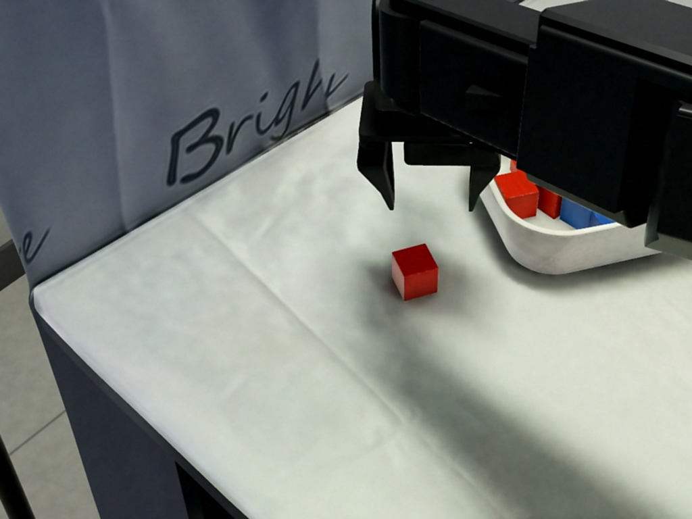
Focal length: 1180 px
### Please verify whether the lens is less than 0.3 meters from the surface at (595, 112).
No.

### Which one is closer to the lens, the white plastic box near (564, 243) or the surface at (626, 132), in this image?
The surface at (626, 132) is in front.

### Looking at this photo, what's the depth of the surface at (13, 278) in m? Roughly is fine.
I'd estimate 2.04 meters.

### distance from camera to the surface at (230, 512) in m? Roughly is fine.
0.89 meters.

